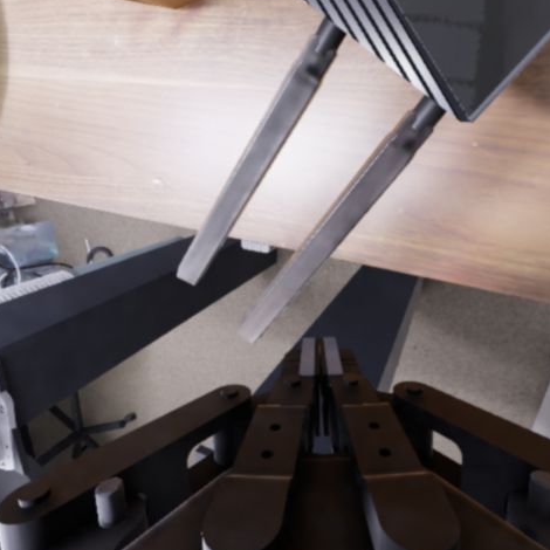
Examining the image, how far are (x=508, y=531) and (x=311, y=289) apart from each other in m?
1.238

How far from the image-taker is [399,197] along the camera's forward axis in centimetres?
23.1

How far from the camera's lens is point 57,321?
63.4 centimetres

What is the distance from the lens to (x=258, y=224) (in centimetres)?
28.7

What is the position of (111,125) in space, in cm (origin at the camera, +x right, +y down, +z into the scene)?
(-13.4, -12.5, 32.1)

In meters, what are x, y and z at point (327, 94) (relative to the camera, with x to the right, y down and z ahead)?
(0.034, -0.116, 0.232)

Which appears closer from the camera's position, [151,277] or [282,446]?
[282,446]

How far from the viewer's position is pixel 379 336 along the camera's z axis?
602 mm

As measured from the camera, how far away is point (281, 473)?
0.070 m

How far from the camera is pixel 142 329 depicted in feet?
2.622

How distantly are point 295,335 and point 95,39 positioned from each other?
1.184 m

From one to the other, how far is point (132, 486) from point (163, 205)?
269mm

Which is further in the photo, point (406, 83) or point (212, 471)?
point (406, 83)

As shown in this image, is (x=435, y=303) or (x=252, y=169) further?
(x=435, y=303)

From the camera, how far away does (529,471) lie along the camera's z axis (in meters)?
0.074

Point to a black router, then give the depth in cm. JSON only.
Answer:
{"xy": [421, 12], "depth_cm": 12.0}

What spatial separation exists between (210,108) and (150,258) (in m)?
0.695

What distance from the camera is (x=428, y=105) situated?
13.4 centimetres
